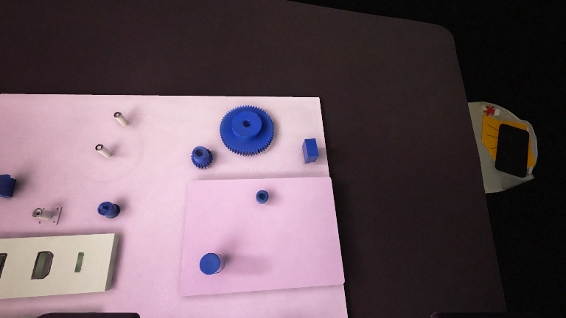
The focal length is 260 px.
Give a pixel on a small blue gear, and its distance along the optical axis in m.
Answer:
(203,156), 0.265 m

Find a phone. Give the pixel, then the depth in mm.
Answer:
(507, 149), 681 mm

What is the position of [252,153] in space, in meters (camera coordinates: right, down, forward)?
(-0.035, -0.006, 0.292)

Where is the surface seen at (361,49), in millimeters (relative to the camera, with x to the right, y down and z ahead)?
(116, -162, 380)

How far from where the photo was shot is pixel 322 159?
0.986ft

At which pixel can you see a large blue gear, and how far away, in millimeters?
(245, 138), 281 millimeters

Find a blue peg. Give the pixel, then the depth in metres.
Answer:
(211, 265), 0.202 metres

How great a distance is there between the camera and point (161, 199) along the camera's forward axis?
0.265m

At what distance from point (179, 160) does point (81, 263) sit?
12.6cm

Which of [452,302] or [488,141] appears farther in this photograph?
[488,141]

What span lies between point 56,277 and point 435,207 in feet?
1.268

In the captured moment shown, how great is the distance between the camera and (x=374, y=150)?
319 millimetres

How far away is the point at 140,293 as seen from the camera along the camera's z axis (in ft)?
0.763

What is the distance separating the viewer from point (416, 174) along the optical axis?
12.33 inches

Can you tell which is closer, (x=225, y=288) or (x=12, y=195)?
(x=225, y=288)

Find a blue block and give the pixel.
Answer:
(311, 155)

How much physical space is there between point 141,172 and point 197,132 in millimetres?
72

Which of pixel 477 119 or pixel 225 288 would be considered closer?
pixel 225 288

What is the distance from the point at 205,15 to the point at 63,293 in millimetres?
367

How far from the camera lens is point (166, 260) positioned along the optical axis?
24.5 cm

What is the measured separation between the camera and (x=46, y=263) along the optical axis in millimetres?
236

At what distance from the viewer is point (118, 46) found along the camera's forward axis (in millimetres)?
338
